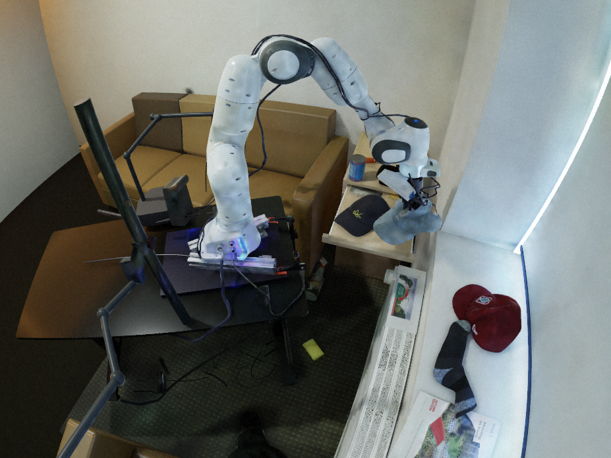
Could you estimate how far pixel column 338, row 341 is from the camera?
approximately 1634 mm
Camera-to-blue cap located at column 405, row 221 range?
approximately 1034 mm
What distance is the dark sock located at column 449, row 356 from the camera at?
approximately 768 mm
